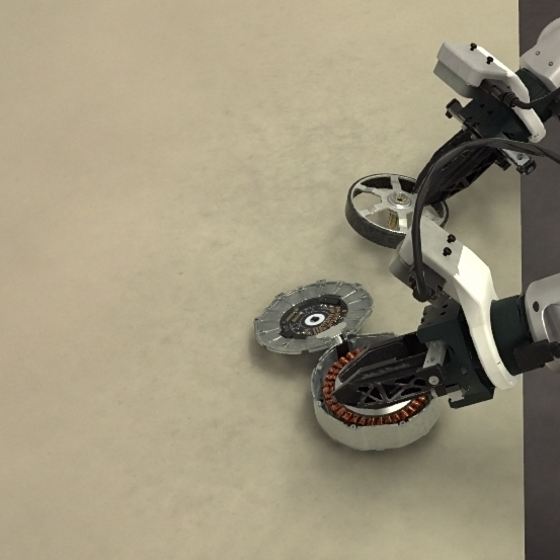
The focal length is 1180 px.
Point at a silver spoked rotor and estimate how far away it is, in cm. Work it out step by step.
Pixel: (399, 195)
Edges: (347, 199), (406, 214)
Size in pixels = sqrt((406 - 347)^2 + (214 - 199)^2) = 61 px
Real size: about 5.1 cm
Depth = focal length * real size / size in pixels = 1180 * 5.1 / 61 = 98.7 cm
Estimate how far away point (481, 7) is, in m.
1.287
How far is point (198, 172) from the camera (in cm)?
109.1
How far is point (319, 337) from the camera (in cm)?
88.1
